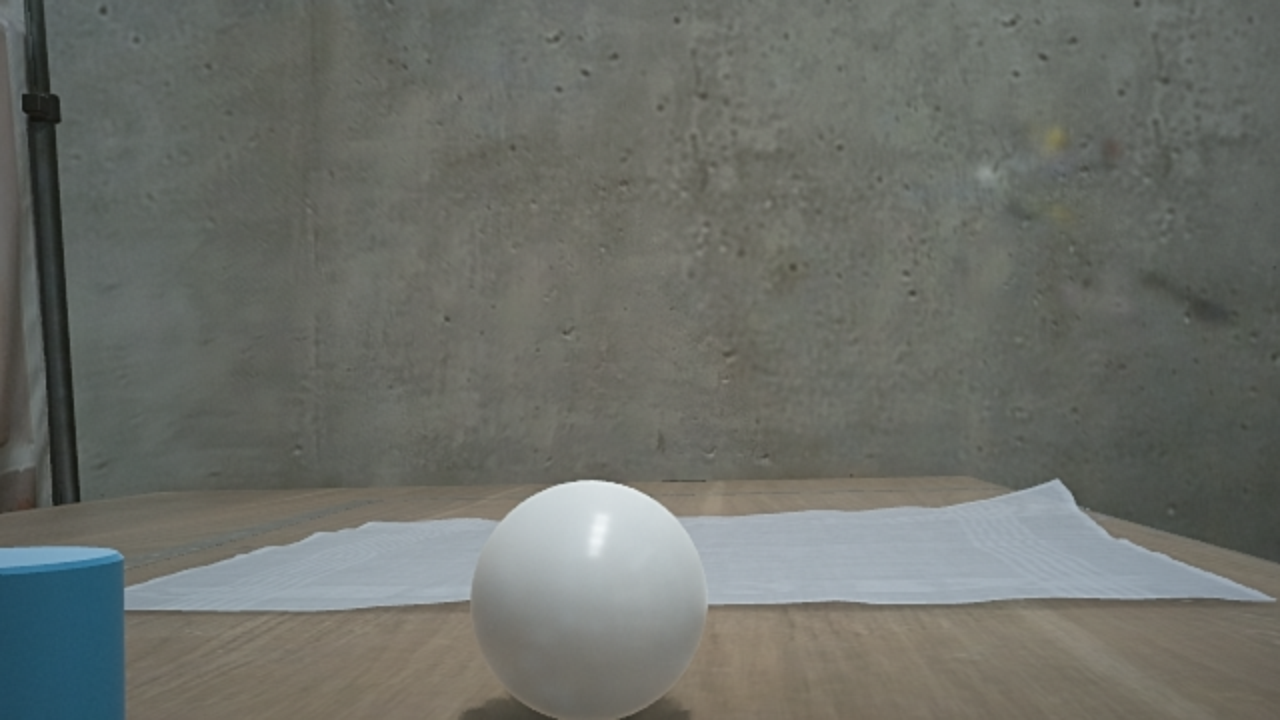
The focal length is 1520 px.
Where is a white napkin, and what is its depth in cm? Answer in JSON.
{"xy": [833, 545], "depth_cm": 65.7}
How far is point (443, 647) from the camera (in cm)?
40.4
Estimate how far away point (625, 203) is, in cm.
138.3
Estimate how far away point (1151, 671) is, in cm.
34.3
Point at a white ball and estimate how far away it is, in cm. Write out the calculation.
Position in the image: (609, 591)
Endpoints: (470, 600), (707, 600)
Apparent size = 707 - 470 = 237 px
True size ~ 4.5 cm
Depth = focal length * true size / apparent size = 1520 * 4.5 / 237 = 28.9 cm
